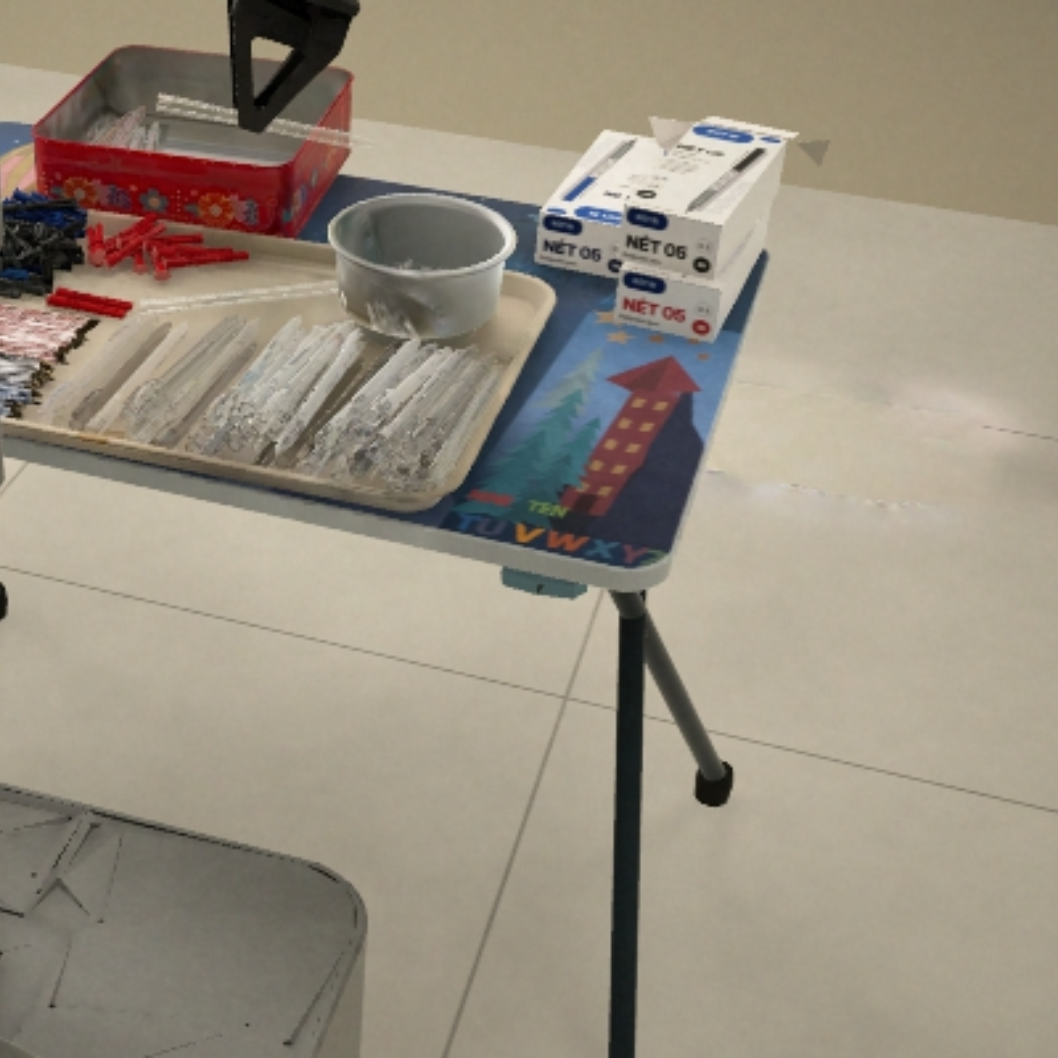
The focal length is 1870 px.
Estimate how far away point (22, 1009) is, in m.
1.015
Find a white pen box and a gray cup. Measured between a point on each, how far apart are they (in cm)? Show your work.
White pen box: at (723, 186), depth ≈ 117.7 cm
Gray cup: at (458, 300), depth ≈ 111.5 cm
Offset across the image ≈ 19.1 cm
Depth offset = 117.7 - 111.5 = 6.2 cm
Total distance = sqrt(offset across the image^2 + depth offset^2) = sqrt(19.1^2 + 6.2^2) = 20.1 cm
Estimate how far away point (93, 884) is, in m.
1.088
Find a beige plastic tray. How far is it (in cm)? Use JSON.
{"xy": [530, 294], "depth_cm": 119.8}
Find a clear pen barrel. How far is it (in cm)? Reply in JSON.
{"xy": [408, 450], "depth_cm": 100.9}
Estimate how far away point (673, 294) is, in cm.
115.8
